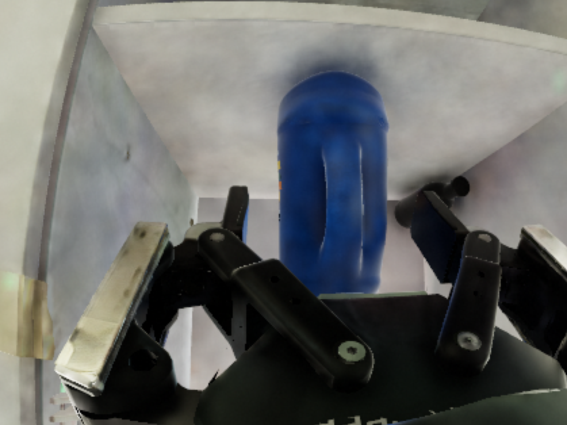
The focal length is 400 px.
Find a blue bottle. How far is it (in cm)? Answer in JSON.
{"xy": [333, 145], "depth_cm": 14.5}
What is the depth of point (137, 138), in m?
0.206
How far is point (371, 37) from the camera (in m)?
0.146
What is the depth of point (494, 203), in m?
0.258
